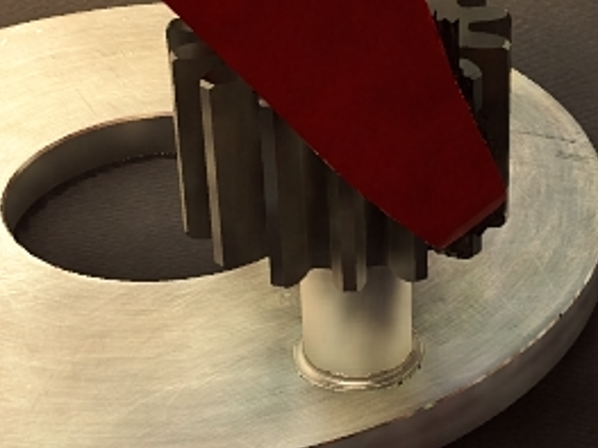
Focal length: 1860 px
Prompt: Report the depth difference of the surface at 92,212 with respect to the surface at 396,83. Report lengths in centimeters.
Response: around 11.0 cm

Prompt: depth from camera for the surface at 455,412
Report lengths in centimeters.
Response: around 24.7 cm

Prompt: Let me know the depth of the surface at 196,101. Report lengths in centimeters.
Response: around 22.4 cm

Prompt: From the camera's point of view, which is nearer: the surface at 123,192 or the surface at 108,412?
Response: the surface at 108,412

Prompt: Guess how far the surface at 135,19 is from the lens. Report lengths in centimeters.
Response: around 34.5 cm

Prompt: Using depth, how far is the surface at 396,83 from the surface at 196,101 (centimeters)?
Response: around 3.7 cm

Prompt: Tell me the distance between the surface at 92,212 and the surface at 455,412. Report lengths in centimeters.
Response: around 8.3 cm

